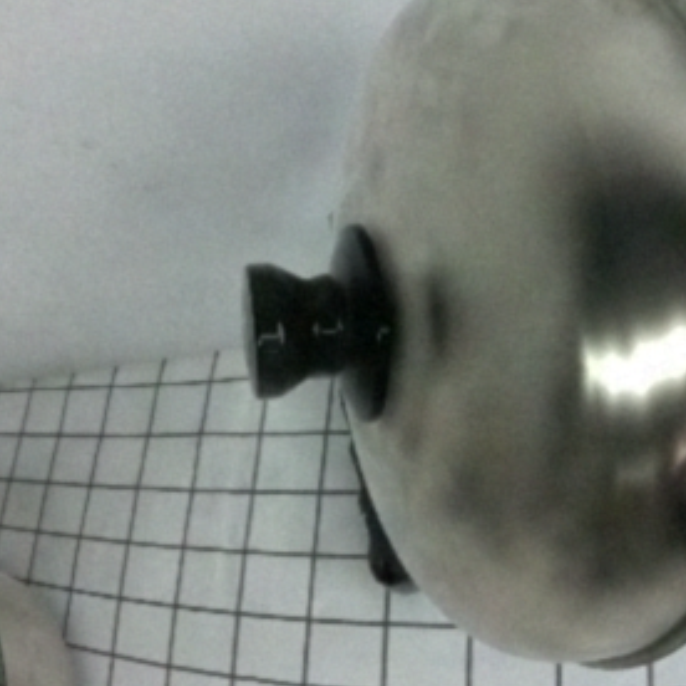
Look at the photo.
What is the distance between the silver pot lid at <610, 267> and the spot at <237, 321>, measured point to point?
14.7 in
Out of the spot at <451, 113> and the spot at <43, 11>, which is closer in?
the spot at <451, 113>
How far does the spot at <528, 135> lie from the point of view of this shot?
4.4 in
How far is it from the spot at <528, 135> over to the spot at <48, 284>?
15.4 in
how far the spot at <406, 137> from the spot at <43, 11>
7.8 in
